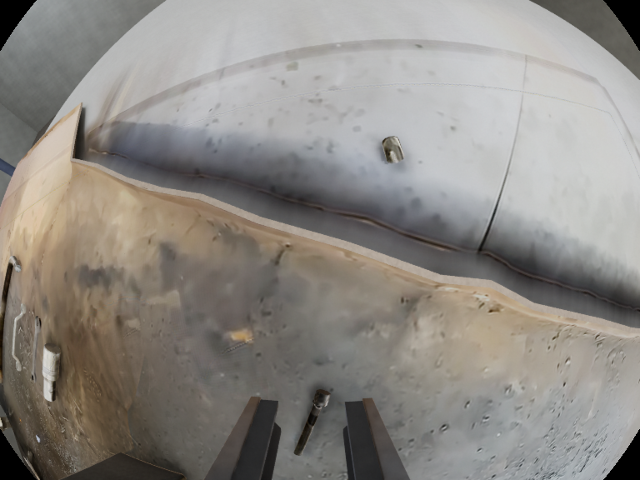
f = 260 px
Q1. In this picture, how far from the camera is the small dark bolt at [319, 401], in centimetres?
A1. ~13.0 centimetres

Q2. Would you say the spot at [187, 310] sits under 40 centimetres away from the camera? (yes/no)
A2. yes

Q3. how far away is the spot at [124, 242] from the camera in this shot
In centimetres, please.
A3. ~18.7 centimetres

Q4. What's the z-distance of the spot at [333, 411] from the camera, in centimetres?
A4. ~13.4 centimetres

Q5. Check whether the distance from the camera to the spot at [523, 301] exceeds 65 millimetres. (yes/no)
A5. yes

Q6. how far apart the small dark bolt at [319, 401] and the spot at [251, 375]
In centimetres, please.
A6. ~4.8 centimetres

